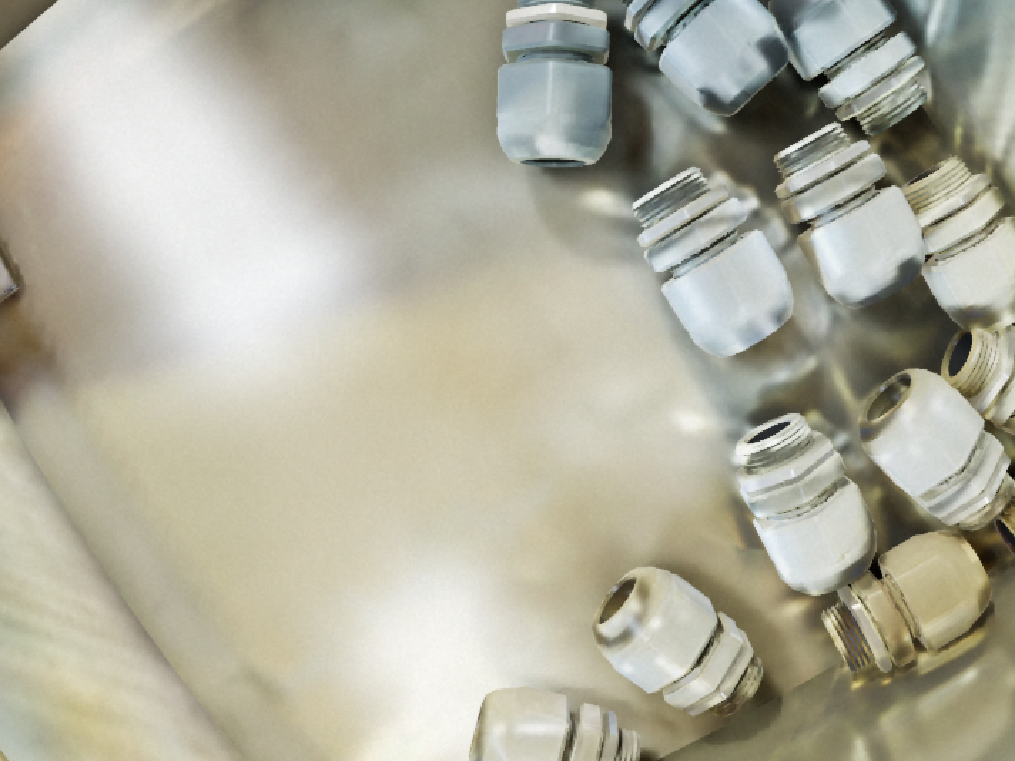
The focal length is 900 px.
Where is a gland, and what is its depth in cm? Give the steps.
Pixel: (713, 660)
Edges: (645, 691), (711, 603)
Size in the image = sqrt((711 - 645)^2 + (691 - 603)^2) = 110 px
Actual size ≈ 3.0 cm
Depth = focal length * actual size / size in the image = 900 * 3.0 / 110 = 24.5 cm
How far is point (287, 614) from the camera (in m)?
0.249
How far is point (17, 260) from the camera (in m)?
0.239
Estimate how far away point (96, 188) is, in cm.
23.9
